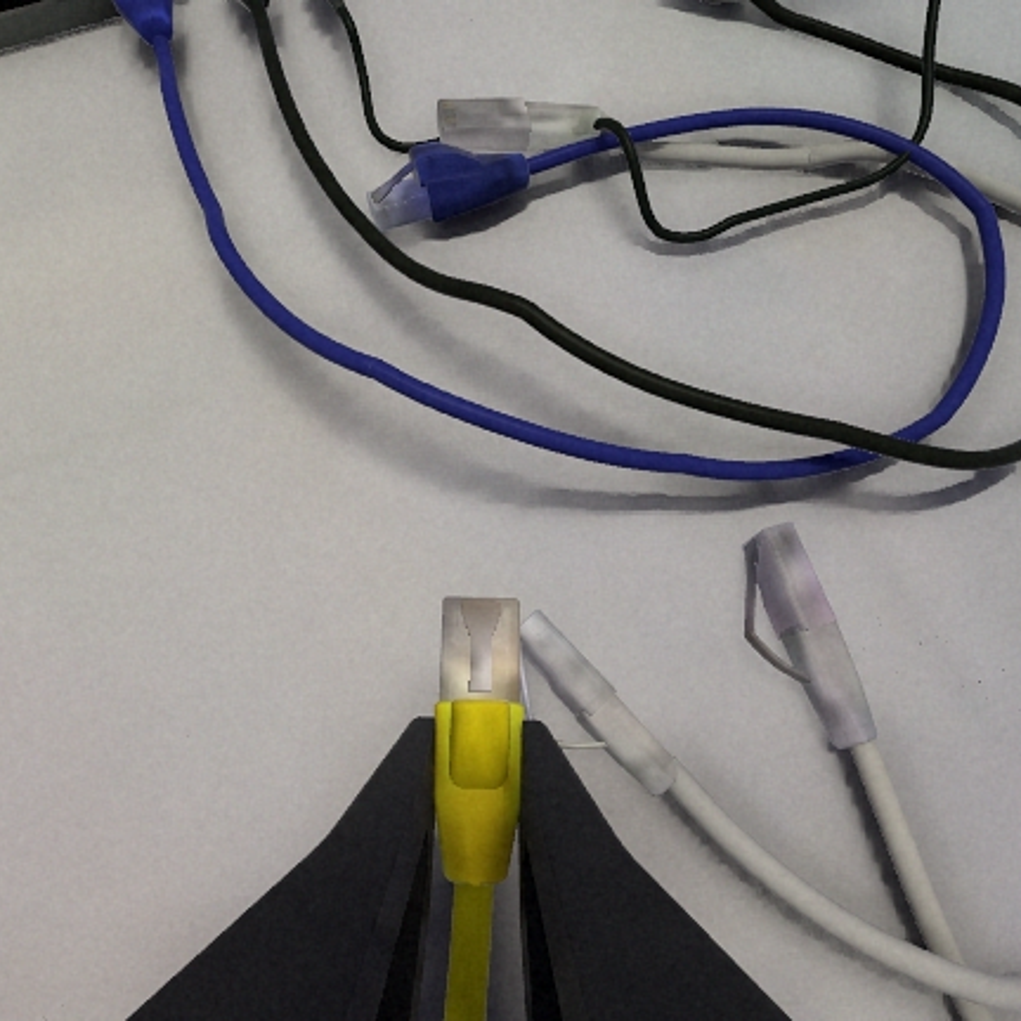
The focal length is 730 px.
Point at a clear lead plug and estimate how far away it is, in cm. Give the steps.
Location: (800, 632)
Edge pixels: (751, 536), (842, 749)
Span in the image = √((842 − 751)² + (749 − 536)²) = 232 px
True span ≈ 4.3 cm
Depth = focal length × true span ÷ span in the image = 730 × 4.3 ÷ 232 = 13.5 cm
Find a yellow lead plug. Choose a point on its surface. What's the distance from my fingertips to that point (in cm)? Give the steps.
Where the fingertips would meet: at (478, 752), depth ≈ 10.6 cm
Yellow lead plug: at (471, 783), depth ≈ 10.0 cm
Forward = object depth − fingertip depth = 10.0 − 10.6 = -0.6 cm
Right of the fingertips ≈ -0.1 cm
Down from the fingertips ≈ 0.2 cm
Distance = √(forward² + right² + down²) = √((-0.6)² + (-0.1)² + 0.2²) = 0.6 cm
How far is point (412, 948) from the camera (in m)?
0.09
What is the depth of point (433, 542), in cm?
15.8
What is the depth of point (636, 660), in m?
0.15
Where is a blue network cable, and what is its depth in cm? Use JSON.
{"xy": [204, 192], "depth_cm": 16.5}
